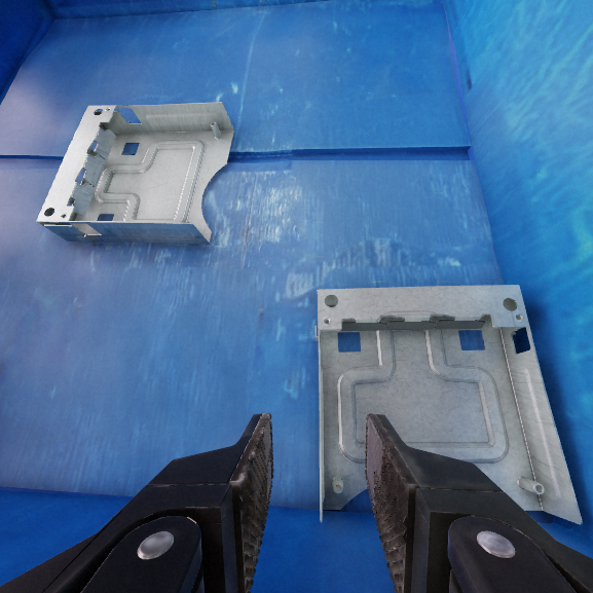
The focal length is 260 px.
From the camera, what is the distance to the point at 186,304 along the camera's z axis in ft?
0.610

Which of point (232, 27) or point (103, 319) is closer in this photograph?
point (103, 319)

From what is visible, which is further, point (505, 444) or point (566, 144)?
point (566, 144)

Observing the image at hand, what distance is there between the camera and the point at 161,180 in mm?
238

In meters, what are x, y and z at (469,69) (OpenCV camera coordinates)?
(0.144, -0.182, 0.236)

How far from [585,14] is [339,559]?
0.296m

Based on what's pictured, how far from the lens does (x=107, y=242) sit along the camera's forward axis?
0.219 meters

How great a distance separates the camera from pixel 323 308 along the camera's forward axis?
146 mm

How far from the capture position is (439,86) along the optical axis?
9.84 inches

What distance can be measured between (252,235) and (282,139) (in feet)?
0.314

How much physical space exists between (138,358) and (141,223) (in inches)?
3.52

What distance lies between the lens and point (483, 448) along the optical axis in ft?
0.406

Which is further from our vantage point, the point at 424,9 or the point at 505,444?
the point at 424,9

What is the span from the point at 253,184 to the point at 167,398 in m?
0.171

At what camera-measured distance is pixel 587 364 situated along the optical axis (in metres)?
0.110

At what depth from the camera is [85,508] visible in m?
0.127

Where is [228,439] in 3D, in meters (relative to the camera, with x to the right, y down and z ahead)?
(-0.039, 0.084, 0.144)
